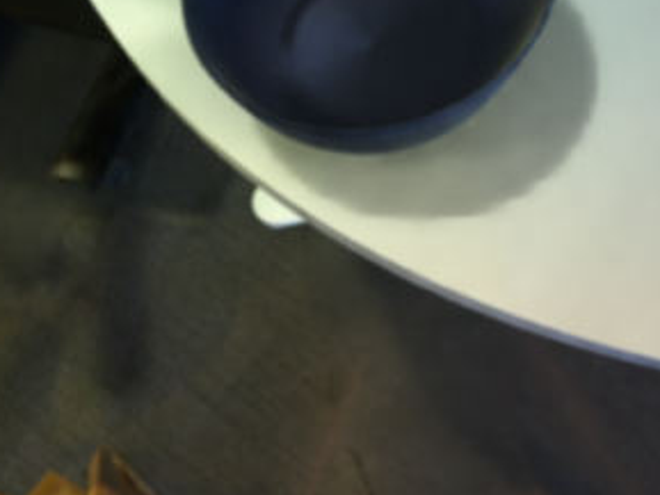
point [243, 455] distance to camera = 105.4 centimeters.
camera proximity point [368, 363] vs point [393, 192] = Point [393, 192].
point [560, 85] camera range = 36.8 centimeters.
point [1, 279] depth value = 118.2 centimeters.
point [81, 119] z-depth = 114.0 centimeters.
